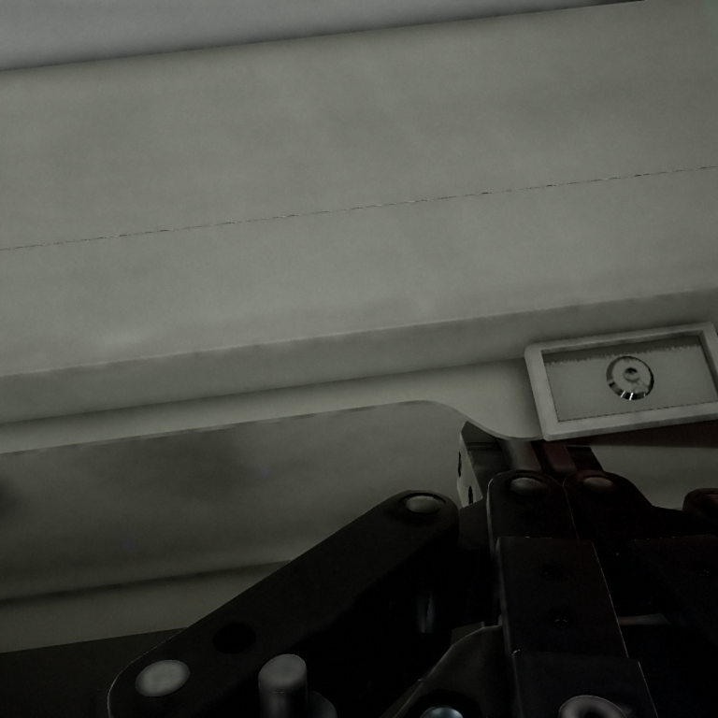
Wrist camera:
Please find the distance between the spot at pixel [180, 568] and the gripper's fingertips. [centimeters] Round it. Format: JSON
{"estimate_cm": 22}
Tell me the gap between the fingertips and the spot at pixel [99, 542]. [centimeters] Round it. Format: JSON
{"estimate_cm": 19}
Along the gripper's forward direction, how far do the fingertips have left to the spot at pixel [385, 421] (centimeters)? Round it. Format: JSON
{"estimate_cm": 4}
